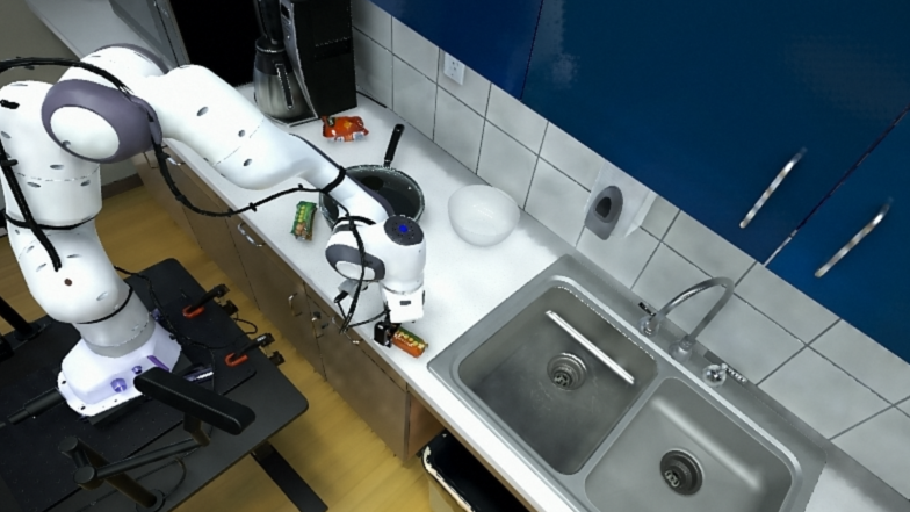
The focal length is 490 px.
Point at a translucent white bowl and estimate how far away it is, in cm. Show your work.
Pixel: (486, 222)
Edges: (449, 215), (520, 215)
Apparent size = 520 − 449 = 71 px
Real size ≈ 20.0 cm
Distance = focal length × real size ÷ apparent size = 490 × 20.0 ÷ 71 = 138.0 cm
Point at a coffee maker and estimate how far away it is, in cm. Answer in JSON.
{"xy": [298, 19], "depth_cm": 132.6}
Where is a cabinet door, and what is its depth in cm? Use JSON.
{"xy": [375, 406], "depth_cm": 157.7}
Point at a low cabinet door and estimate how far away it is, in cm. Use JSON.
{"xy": [228, 260], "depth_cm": 188.3}
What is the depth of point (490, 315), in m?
1.244
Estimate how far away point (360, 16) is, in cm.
153.3
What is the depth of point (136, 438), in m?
1.024
